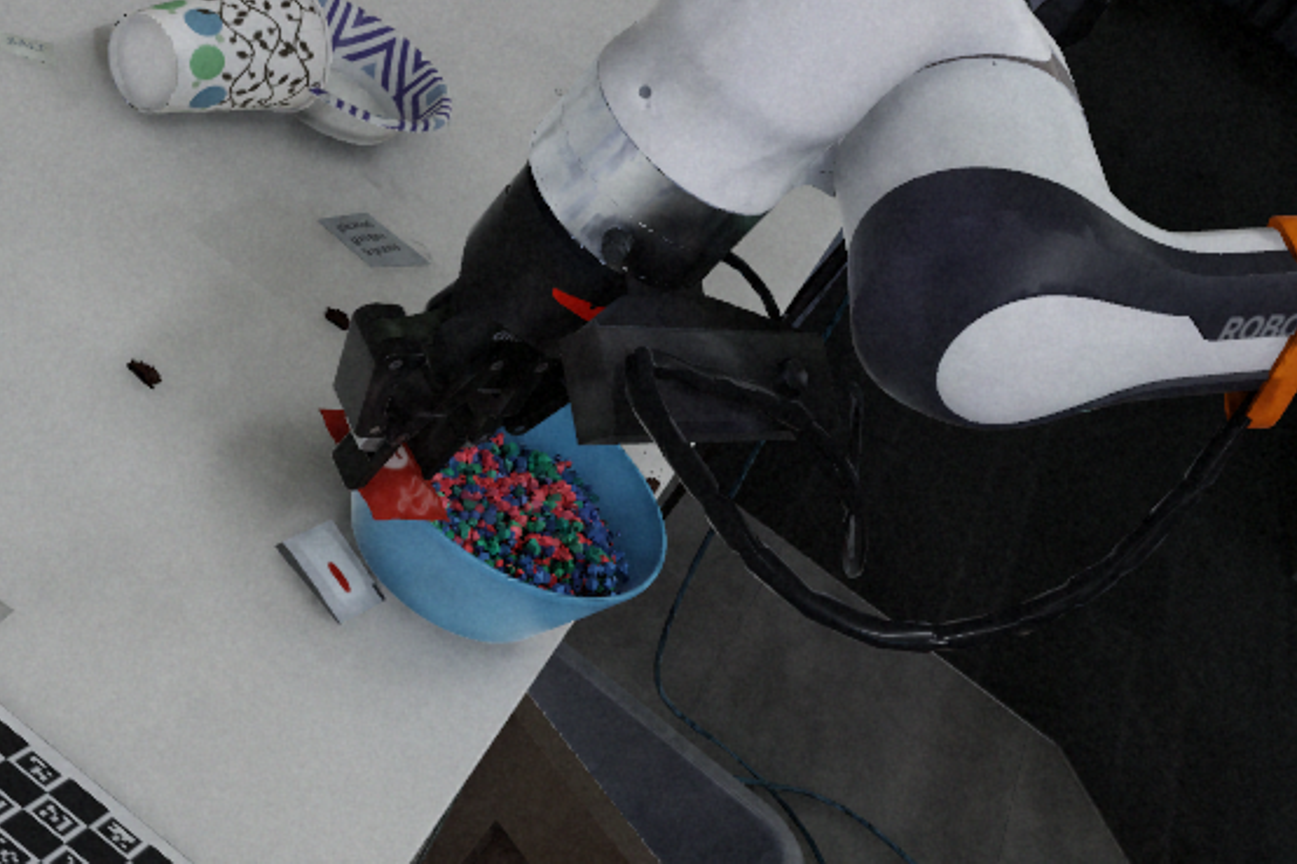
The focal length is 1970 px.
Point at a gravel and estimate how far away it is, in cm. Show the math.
Position in the image: (584, 560)
Opposite edges: (559, 545), (627, 566)
Apparent size = √((627 − 559)² + (566 − 545)²) = 71 px
Actual size ≈ 3.7 cm
Depth = focal length × actual size / apparent size = 1970 × 3.7 / 71 = 102.7 cm
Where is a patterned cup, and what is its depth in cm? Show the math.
Position in the image: (169, 64)
Opposite edges: (110, 40), (329, 40)
Apparent size = 329 − 110 = 219 px
Actual size ≈ 13.2 cm
Depth = focal length × actual size / apparent size = 1970 × 13.2 / 219 = 118.7 cm
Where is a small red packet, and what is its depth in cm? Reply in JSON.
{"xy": [385, 495], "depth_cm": 85.4}
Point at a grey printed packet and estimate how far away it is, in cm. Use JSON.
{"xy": [364, 244], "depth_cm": 119.0}
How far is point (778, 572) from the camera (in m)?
0.646
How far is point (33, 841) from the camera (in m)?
0.702
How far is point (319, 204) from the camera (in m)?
1.201
